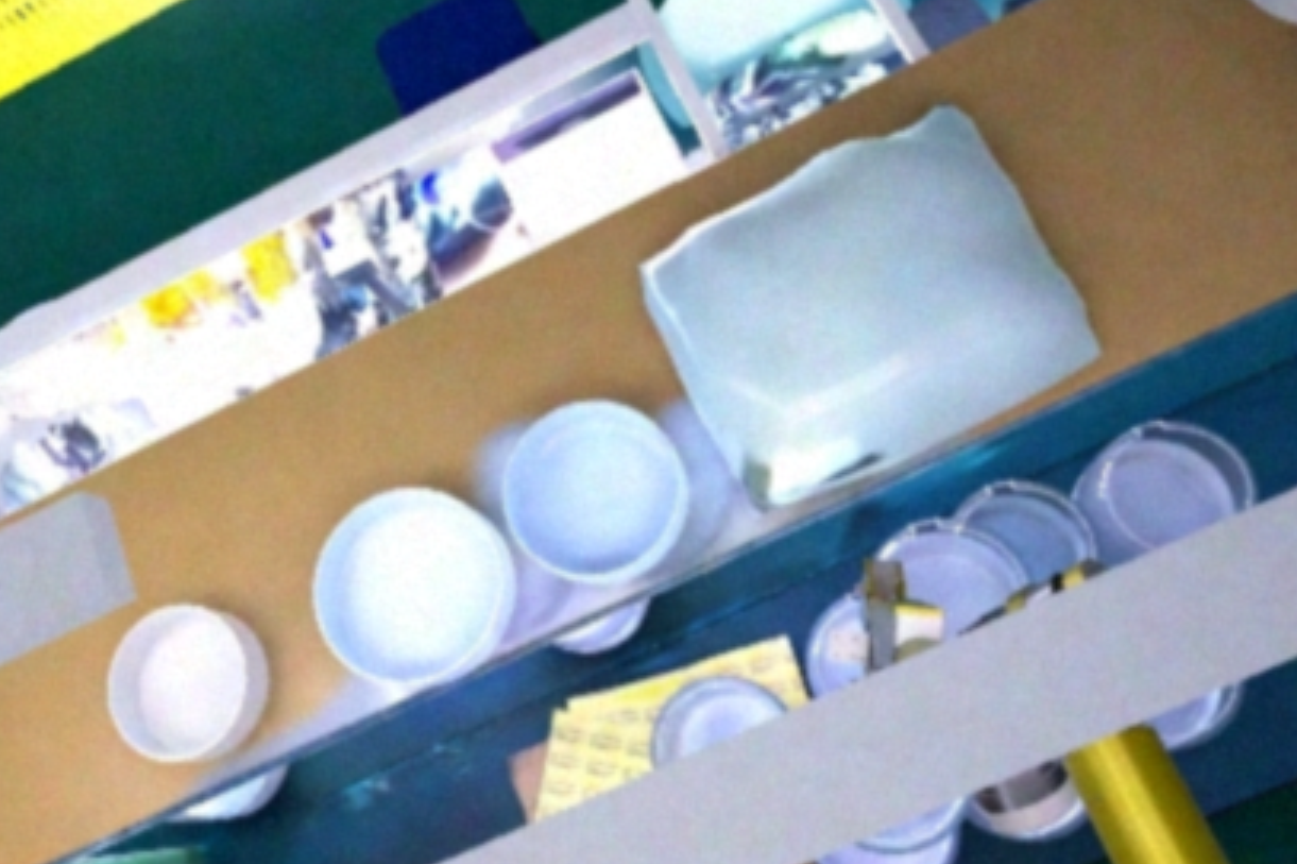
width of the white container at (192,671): 0.17 metres
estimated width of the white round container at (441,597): 0.21 metres
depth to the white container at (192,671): 1.44 metres
